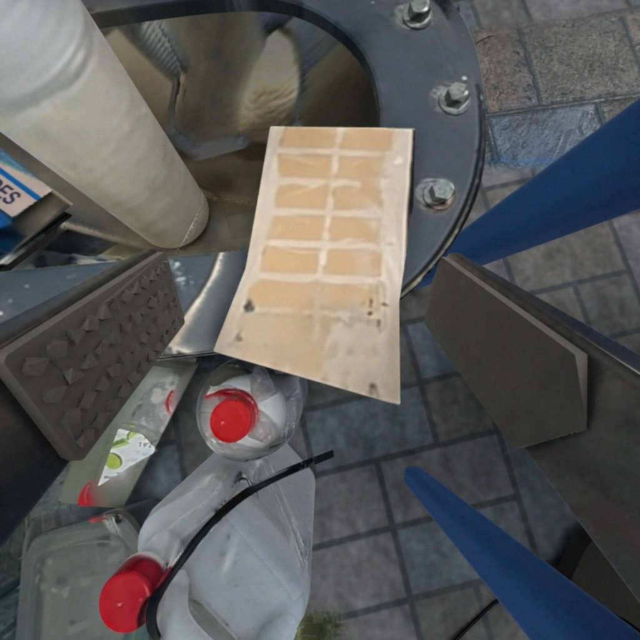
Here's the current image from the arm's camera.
How close are the fingertips to the spot at pixel (x=332, y=452), distance-wise?
1. 1.9 in
2. 3.3 in
3. 9.9 in
4. 5.7 in
=> 3
Sideways adjustment for the spot at pixel (x=594, y=133)?
1. left: 7.4 in
2. right: 7.4 in
=> 2
How far is the spot at pixel (x=244, y=179) from my fingertips?
1. 12.3 in
2. 7.5 in
=> 2
Should the arm shift up or down, in the image from its camera, to be aimed at the spot at pixel (x=594, y=133)?
1. up
2. down
=> 1
Question for the scene: gripper goes 11 in ahead in its facing direction — is the spot at pixel (x=594, y=133) still beyond it?
1. No
2. Yes
=> 1
